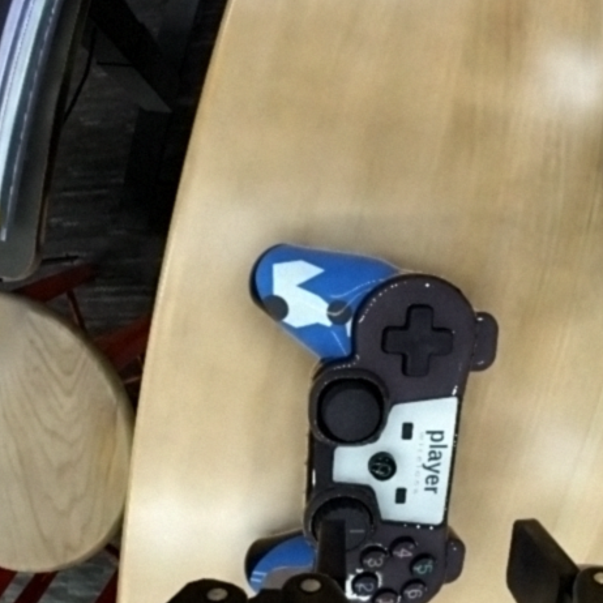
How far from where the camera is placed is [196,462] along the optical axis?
0.810 feet

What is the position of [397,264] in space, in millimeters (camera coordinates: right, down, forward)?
(40, -16, 239)

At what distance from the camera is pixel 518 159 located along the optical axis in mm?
235

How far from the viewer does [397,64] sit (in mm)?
231

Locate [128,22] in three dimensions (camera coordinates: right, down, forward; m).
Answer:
(-0.229, -0.372, 0.681)

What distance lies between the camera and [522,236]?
0.239m

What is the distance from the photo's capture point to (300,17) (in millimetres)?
229

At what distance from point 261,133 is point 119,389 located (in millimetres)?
399

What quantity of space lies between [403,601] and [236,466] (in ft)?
0.307

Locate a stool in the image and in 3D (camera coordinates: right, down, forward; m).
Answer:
(34, 384), at (-0.280, 0.082, 0.554)

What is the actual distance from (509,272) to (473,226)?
26mm

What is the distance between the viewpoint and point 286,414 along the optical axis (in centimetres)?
24.5

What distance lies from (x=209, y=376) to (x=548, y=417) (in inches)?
6.14

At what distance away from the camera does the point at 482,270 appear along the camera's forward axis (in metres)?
0.240

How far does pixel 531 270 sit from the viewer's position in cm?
24.0
